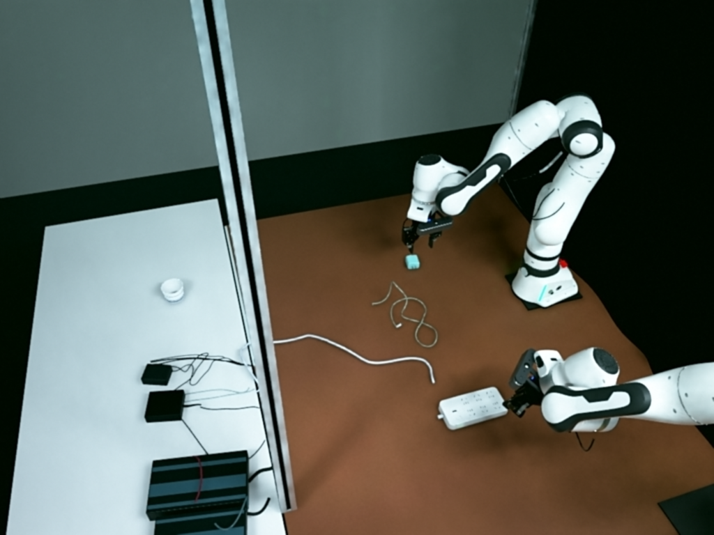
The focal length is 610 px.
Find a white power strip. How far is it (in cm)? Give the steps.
Location: (488, 408)
Edge pixels: (438, 417), (503, 399)
Size in pixels = sqrt((503 - 438)**2 + (417 - 399)**2) = 67 px
Physical size ~ 20.4 cm
Depth = focal length * physical size / size in pixels = 610 * 20.4 / 67 = 185.7 cm
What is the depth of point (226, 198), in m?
0.893
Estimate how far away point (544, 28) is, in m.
2.092
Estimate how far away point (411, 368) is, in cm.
190.9
